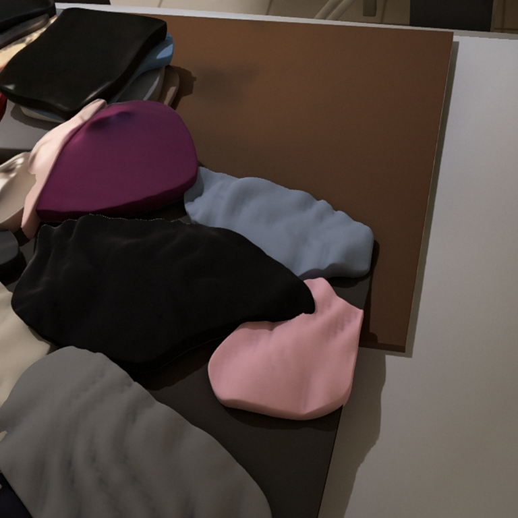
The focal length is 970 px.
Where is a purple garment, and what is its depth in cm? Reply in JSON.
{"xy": [123, 163], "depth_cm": 128.8}
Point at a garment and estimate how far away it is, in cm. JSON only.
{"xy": [177, 299], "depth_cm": 112.3}
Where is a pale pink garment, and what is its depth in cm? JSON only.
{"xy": [41, 166], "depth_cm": 131.8}
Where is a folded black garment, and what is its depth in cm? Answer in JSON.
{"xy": [83, 60], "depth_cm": 144.9}
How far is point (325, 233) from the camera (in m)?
1.297
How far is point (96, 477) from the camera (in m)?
1.020
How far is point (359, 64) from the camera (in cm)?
154.6
